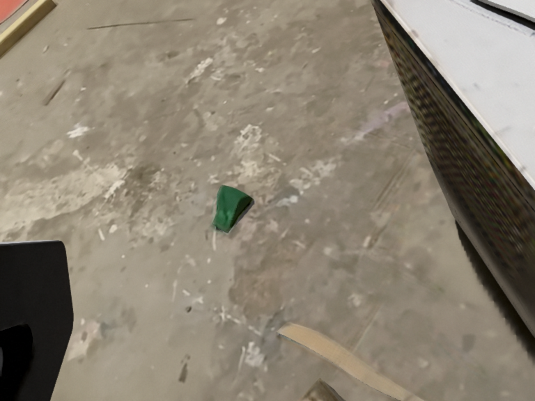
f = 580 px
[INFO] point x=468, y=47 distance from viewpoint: 11.6 inches
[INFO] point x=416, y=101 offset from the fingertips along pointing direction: 12.9 inches
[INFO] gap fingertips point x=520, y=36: 9.8 inches
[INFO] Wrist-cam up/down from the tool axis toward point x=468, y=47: up
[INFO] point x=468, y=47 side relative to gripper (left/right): right
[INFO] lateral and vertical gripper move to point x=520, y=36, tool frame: right by 4.6 inches; up by 0.9 inches
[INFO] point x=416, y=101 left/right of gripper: right
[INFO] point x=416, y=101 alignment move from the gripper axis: right by 3.8 inches; down by 1.0 inches
